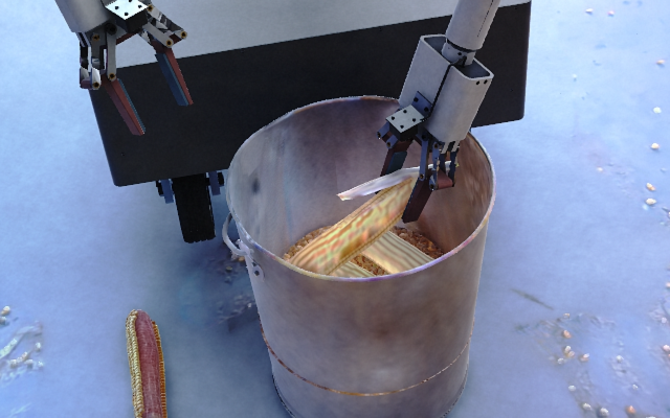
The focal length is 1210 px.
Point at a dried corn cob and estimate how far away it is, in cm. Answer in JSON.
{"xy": [141, 339], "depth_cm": 162.0}
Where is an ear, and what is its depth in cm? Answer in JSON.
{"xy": [329, 244], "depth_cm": 133.3}
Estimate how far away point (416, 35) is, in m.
1.492
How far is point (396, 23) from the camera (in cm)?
147.5
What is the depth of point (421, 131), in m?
1.308
